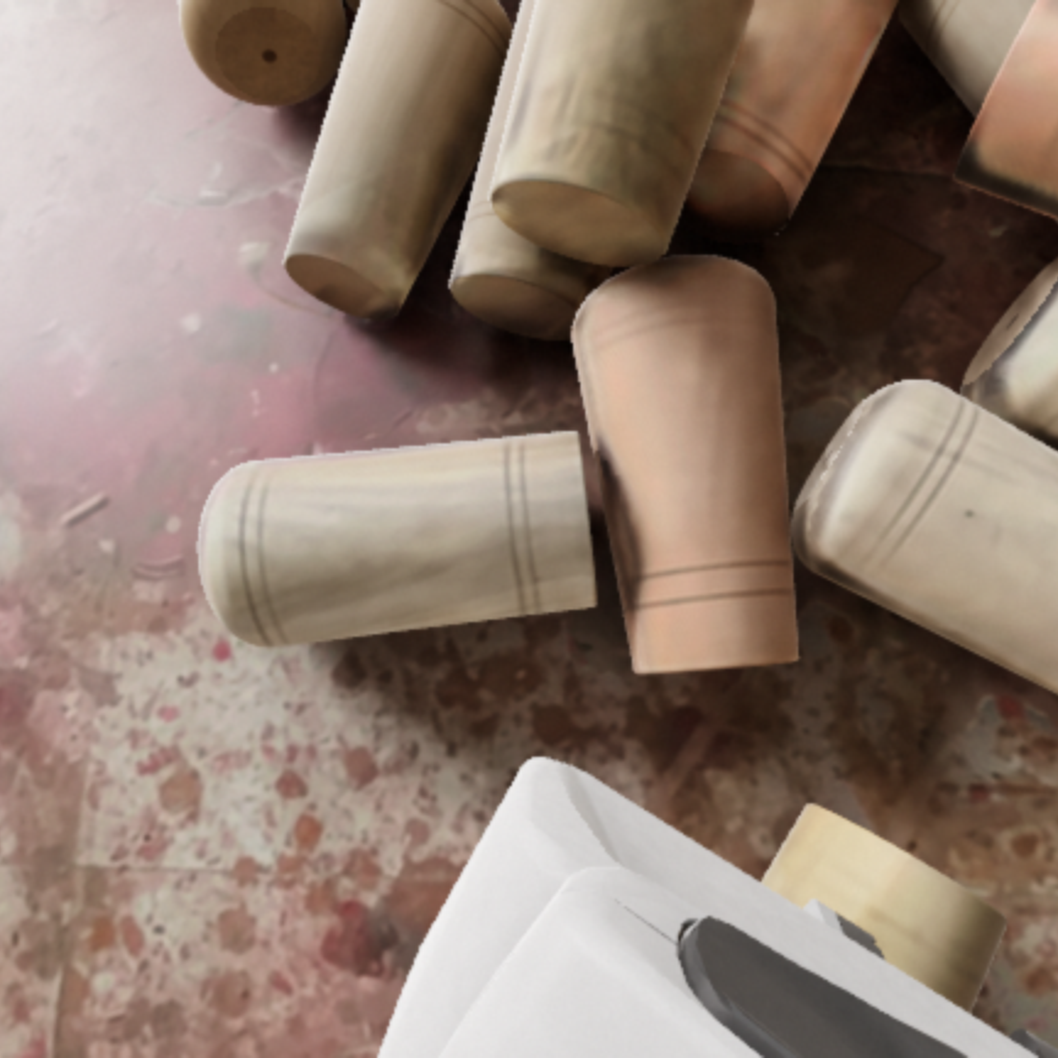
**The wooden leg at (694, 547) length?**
about 0.125 m

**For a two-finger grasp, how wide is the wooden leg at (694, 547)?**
about 0.059 m

